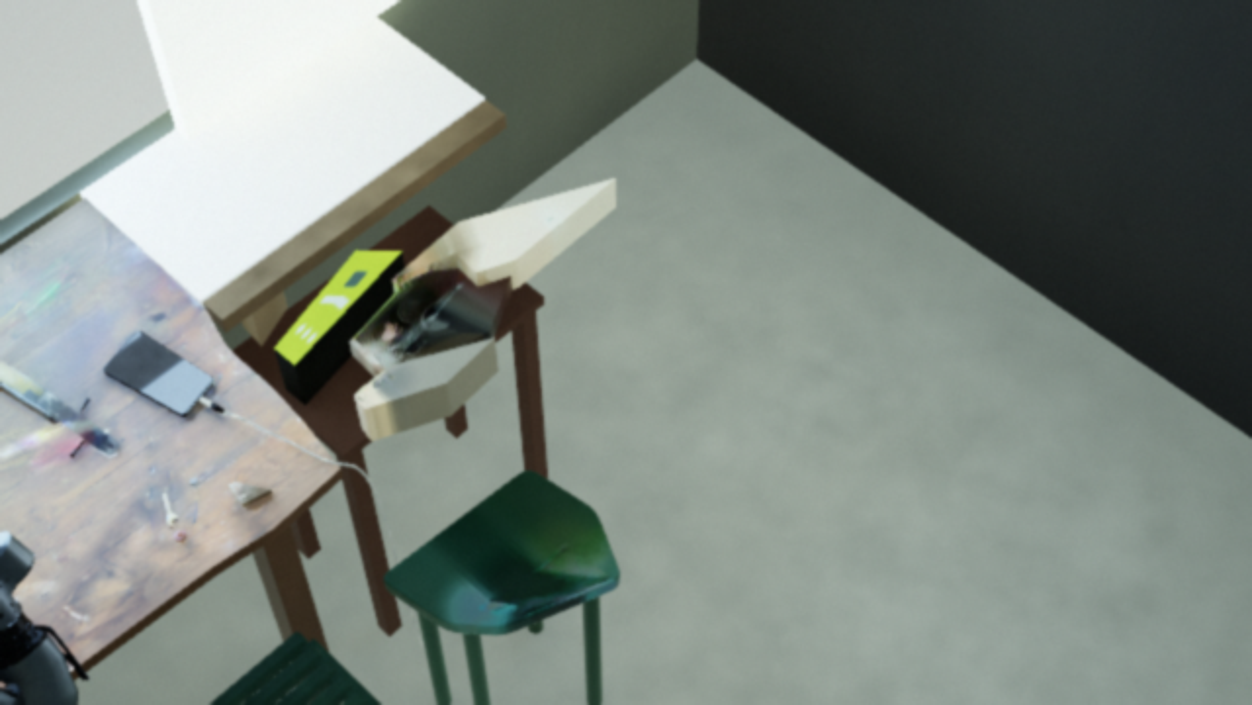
**Tell me the distance from the camera to the green stool at (529, 543).**
2.73m

**How wide is the lime green carton at (304, 357), for grasping purposes?**
0.08m

**How far is the phone at (141, 357) from where the picture was taken?**
2.57m

